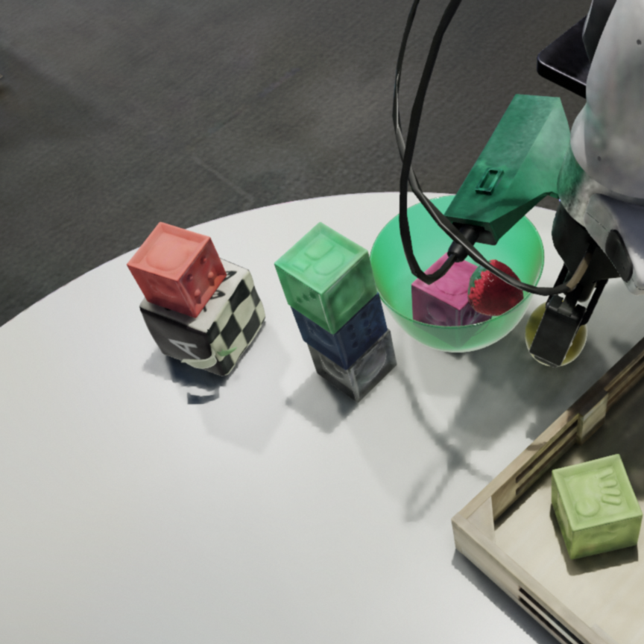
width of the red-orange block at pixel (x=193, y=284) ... 7.4 cm.
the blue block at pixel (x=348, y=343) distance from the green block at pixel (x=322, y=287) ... 8.4 cm.
